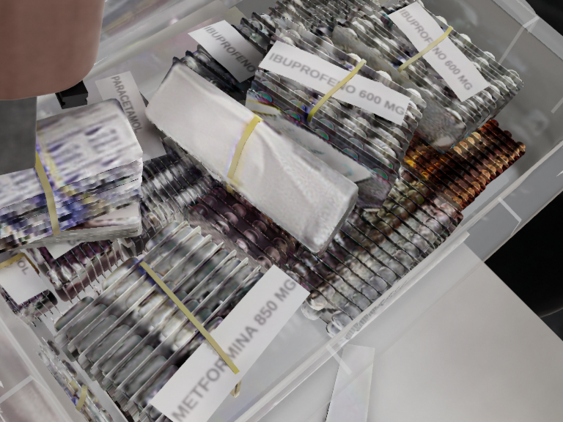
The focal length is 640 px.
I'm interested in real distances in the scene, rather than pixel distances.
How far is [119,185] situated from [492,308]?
25.5cm

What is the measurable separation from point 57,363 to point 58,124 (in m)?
0.119

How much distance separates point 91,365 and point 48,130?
0.391 feet

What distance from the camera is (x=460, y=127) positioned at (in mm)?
383

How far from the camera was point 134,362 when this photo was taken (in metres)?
0.285

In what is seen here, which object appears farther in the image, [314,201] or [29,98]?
[314,201]

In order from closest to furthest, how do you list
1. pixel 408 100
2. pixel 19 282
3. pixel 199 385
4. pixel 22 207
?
pixel 199 385 < pixel 22 207 < pixel 19 282 < pixel 408 100

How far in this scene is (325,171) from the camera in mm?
348

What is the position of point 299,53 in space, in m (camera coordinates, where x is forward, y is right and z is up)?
(0.372, 0.011, 0.092)

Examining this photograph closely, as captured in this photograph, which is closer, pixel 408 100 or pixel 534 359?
pixel 408 100

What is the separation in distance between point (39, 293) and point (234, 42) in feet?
0.659

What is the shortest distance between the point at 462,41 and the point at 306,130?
13.2 cm

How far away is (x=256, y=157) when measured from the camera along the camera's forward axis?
13.87 inches

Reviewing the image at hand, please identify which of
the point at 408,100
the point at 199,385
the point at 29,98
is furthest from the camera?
the point at 408,100

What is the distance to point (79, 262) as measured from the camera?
35.1 cm

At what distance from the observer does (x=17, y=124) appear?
22.6 centimetres

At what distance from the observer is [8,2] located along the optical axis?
137 mm

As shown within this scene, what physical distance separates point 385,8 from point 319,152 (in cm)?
11.2

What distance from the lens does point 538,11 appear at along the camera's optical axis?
46.6 centimetres

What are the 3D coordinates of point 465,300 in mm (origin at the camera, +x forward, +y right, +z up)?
(423, 123, -59)

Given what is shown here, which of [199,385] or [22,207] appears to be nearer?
[199,385]

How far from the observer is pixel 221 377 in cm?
28.4

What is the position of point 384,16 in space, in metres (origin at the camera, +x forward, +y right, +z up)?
(0.403, 0.065, 0.124)
